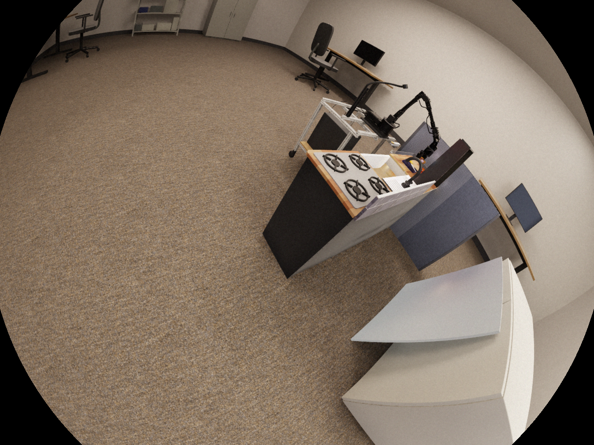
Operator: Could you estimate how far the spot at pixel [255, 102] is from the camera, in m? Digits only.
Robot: 1.89
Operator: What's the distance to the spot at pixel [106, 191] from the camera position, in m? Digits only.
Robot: 0.78
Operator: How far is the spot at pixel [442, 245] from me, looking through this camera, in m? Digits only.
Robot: 1.30
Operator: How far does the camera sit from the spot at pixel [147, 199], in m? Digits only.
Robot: 0.88
